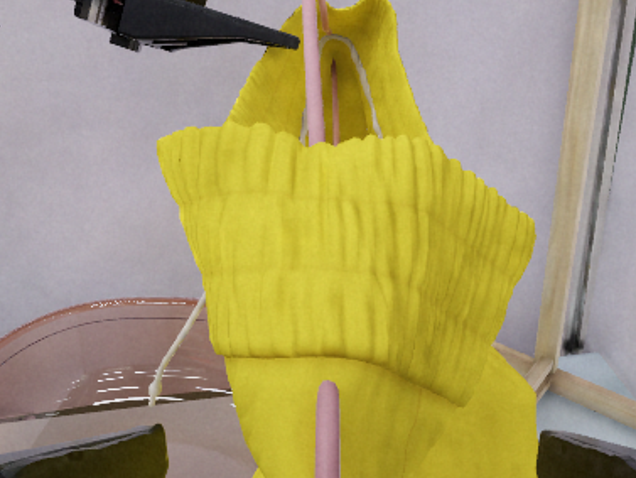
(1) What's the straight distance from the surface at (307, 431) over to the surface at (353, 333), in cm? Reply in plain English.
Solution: The surface at (307, 431) and the surface at (353, 333) are 1.8 cm apart.
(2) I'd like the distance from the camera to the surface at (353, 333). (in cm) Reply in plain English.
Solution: Seen from the camera, the surface at (353, 333) lies at a depth of 10.8 cm.
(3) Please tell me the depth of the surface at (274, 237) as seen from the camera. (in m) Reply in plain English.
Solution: The range from the camera to the surface at (274, 237) is 0.124 m.
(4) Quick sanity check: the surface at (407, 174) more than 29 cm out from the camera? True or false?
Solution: false
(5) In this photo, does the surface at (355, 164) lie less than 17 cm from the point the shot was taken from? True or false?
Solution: true
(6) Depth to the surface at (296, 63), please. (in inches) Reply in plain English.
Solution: The distance between the lens and the surface at (296, 63) is 13.3 in.
